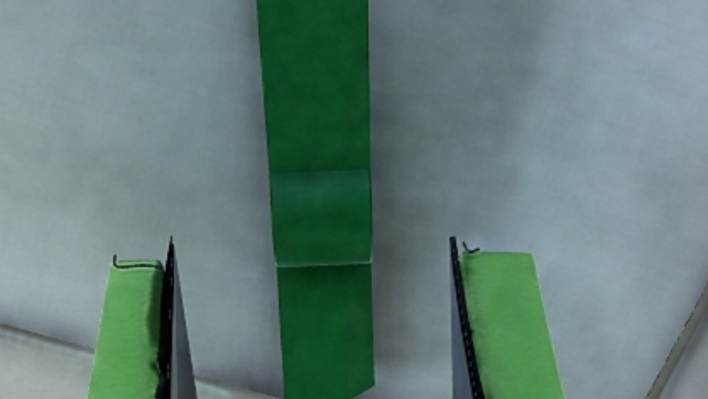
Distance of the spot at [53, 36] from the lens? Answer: about 23.3 cm
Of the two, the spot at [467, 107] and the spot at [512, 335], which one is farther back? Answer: the spot at [467, 107]
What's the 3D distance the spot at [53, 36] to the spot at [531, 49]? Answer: about 7.2 cm
